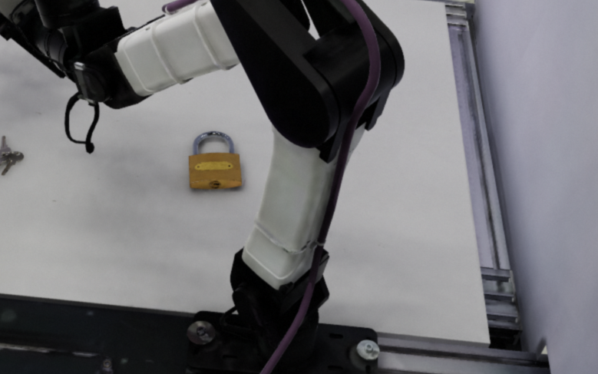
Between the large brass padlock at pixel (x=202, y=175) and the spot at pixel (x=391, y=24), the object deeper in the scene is the spot at pixel (x=391, y=24).
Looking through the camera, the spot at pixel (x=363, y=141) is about 111.6 cm away.
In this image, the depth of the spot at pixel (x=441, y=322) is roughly 91.2 cm.
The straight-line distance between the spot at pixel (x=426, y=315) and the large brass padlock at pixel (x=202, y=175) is 33.1 cm.
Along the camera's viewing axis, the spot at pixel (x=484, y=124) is 119.4 cm out.
